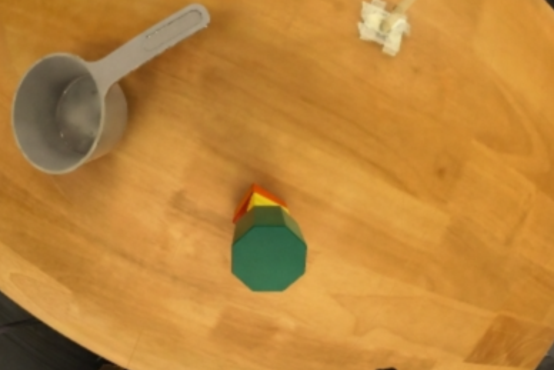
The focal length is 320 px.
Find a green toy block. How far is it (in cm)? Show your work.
Location: (259, 237)
Endpoints: (231, 248), (306, 248)
Span in the image = 306 − 231 = 75 px
Physical span ≈ 3.7 cm
Depth = focal length × physical span ÷ span in the image = 320 × 3.7 ÷ 75 = 15.8 cm
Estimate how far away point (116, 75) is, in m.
0.188
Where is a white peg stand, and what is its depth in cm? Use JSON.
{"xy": [386, 23], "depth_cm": 22.9}
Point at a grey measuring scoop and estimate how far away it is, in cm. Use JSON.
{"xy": [54, 102], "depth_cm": 23.9}
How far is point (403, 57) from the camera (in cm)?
24.6
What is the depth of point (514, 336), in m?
0.276
